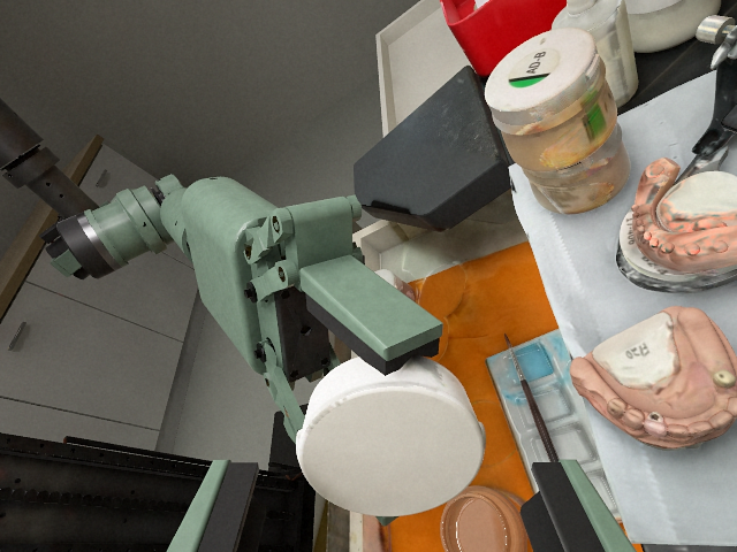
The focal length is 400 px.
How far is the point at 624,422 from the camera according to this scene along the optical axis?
18.0 centimetres

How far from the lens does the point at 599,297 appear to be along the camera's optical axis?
0.24m

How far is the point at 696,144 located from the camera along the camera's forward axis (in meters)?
0.24

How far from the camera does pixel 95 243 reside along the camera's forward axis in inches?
13.05

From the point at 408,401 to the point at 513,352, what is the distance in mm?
333

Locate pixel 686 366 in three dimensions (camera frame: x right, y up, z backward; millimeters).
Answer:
(145, -41, -183)

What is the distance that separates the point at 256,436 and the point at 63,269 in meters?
1.31

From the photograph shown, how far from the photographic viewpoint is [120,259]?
0.35 metres

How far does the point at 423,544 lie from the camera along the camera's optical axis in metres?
0.40

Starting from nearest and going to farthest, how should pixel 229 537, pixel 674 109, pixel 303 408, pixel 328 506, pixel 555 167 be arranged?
1. pixel 229 537
2. pixel 555 167
3. pixel 674 109
4. pixel 328 506
5. pixel 303 408

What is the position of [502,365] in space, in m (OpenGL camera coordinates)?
(0.140, -0.093, -0.420)

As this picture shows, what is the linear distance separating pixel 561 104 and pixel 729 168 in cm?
11.9

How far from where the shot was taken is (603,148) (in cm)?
23.9

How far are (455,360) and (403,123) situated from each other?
12.24 inches

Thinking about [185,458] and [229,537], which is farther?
[185,458]

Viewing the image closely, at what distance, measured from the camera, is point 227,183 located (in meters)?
0.25

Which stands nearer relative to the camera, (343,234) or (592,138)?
(343,234)
